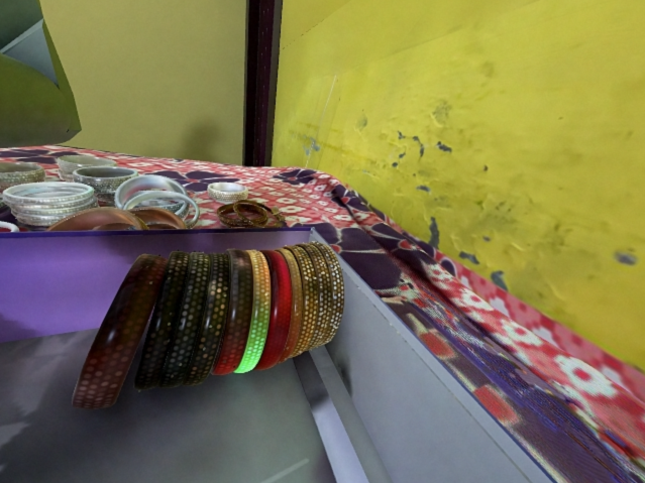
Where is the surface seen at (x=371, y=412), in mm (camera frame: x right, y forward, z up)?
(24, 117, -82)

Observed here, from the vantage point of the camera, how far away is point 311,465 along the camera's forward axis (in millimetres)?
106

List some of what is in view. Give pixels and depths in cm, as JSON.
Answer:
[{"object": "dotted bangle", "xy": [251, 355], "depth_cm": 11.1}]

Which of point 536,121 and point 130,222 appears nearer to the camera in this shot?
point 130,222

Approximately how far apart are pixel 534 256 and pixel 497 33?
0.823 ft

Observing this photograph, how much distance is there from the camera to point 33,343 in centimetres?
13.3

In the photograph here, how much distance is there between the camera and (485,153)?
0.905 feet

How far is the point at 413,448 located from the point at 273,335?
71 millimetres

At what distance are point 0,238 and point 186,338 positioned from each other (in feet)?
0.342

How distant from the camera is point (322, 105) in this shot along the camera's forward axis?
0.725m

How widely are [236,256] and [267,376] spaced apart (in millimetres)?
71

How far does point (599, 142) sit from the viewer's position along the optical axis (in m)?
0.190

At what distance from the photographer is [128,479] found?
94mm

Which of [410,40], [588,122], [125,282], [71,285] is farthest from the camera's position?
[410,40]

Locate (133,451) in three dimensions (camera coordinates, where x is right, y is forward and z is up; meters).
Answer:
(-0.077, 0.101, -0.085)

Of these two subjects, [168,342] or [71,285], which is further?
[71,285]

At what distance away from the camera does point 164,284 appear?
0.336ft

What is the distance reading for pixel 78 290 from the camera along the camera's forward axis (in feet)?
0.441
